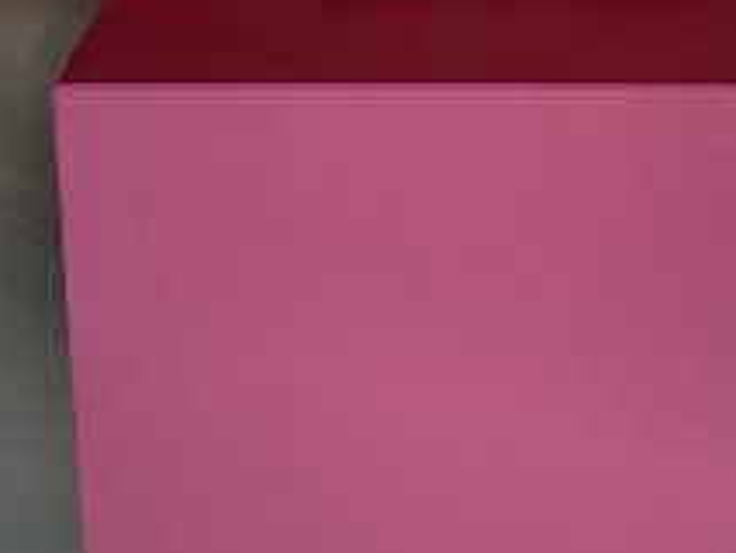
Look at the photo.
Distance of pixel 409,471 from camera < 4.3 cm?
no
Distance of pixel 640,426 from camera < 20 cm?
yes
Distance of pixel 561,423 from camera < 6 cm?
no
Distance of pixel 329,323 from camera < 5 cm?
no
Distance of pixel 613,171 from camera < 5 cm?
no
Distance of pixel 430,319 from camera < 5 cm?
no
